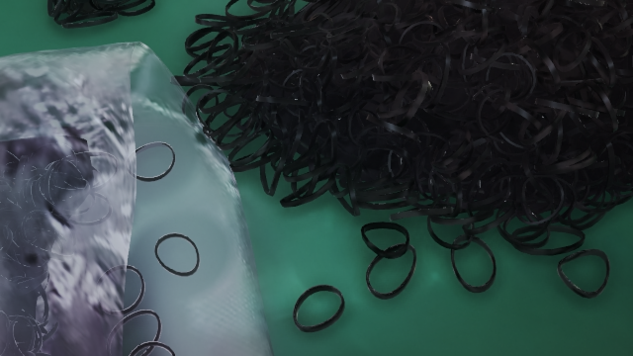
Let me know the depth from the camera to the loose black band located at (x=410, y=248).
476 mm
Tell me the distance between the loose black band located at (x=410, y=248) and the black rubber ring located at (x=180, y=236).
126 mm
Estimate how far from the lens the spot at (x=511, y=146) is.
482 mm
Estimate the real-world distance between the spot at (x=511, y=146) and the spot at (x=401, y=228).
74 mm
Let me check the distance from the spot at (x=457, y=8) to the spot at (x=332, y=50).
75 mm
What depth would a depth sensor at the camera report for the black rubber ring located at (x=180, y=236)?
495 mm
